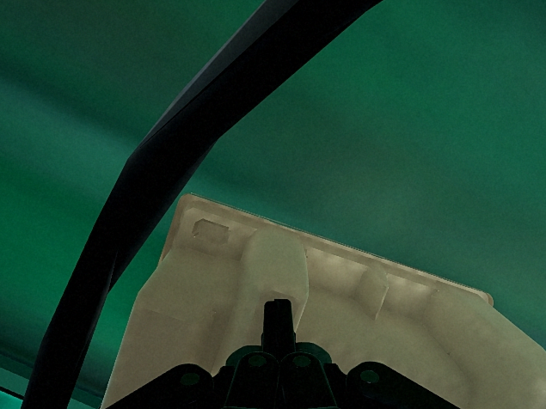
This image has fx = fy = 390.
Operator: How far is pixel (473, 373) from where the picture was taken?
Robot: The depth is 0.196 m.
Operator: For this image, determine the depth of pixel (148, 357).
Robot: I'd say 0.172 m.
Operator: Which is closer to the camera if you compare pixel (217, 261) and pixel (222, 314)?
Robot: Closer: pixel (222, 314)
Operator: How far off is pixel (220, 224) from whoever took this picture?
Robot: Depth: 0.245 m.
